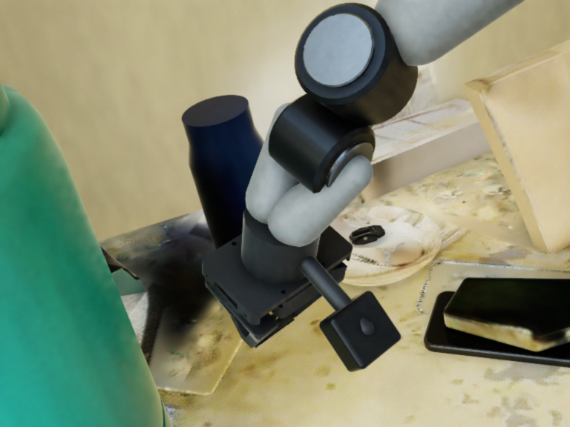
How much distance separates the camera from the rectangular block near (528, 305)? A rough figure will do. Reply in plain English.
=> The rectangular block near (528, 305) sits 0.64 metres from the camera.
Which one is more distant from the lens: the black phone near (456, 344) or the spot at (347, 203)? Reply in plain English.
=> Of the black phone near (456, 344) and the spot at (347, 203), the more distant from the viewpoint is the black phone near (456, 344).
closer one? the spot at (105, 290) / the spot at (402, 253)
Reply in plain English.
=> When the spot at (105, 290) and the spot at (402, 253) are compared by distance to the camera, the closer is the spot at (105, 290).
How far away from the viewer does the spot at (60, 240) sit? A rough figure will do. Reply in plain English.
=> From the viewpoint of this photo, the spot at (60, 240) is 0.39 metres away.
